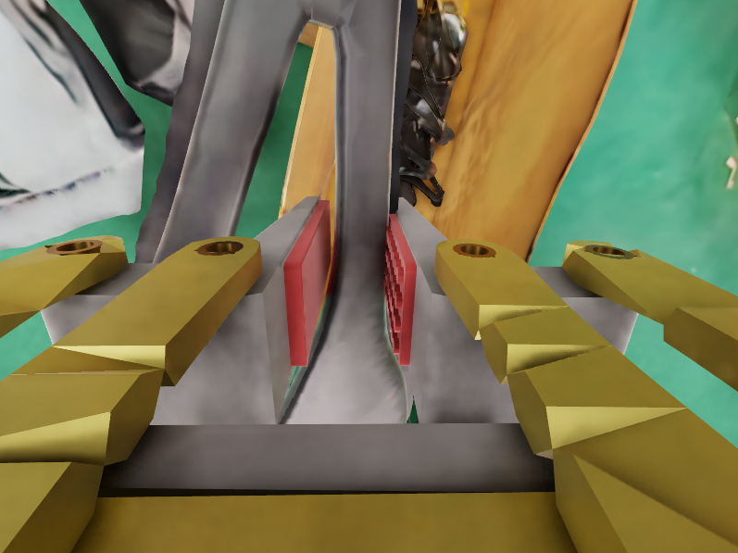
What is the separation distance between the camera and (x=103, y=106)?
0.444m

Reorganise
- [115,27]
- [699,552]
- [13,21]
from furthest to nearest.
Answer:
1. [115,27]
2. [13,21]
3. [699,552]

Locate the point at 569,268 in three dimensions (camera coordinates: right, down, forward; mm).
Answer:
(30, -2, 49)

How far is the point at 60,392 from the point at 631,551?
3.1 cm

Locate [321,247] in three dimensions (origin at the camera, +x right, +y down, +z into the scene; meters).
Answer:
(-0.012, -0.008, 0.086)

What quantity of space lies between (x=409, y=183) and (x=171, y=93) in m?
0.561

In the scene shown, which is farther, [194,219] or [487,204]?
[487,204]

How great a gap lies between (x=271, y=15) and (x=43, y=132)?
60.4 centimetres

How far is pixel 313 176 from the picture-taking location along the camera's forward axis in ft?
1.828

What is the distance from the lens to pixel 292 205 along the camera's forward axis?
0.462 m

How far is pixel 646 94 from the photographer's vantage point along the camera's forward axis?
85.3cm

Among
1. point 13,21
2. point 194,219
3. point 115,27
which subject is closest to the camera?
point 194,219

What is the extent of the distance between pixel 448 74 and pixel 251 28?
2.934ft

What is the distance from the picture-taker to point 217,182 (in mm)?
72

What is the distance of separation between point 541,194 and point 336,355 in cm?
43.2

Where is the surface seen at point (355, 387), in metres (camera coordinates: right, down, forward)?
(-0.005, 0.039, 0.124)

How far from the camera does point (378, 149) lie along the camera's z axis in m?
0.072

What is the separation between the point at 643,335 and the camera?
105.6 centimetres

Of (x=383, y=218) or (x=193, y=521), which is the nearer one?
(x=193, y=521)

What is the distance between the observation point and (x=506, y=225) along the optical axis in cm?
51.1

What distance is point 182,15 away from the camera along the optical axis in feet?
1.595

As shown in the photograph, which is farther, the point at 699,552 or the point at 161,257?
the point at 161,257

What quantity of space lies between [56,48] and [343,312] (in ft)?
2.030
